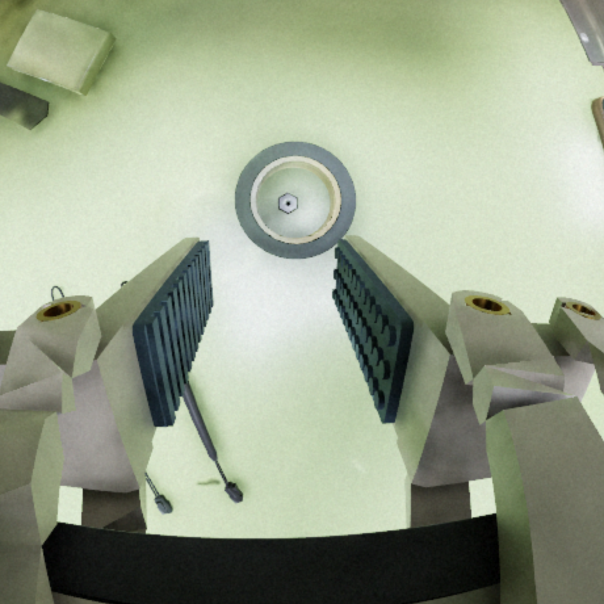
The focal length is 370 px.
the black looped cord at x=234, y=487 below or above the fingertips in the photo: below
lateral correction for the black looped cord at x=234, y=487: left
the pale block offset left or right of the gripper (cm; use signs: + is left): 12.5
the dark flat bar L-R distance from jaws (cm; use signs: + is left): 13.9
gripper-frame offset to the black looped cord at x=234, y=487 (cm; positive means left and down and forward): 2.7, 15.4, 5.3
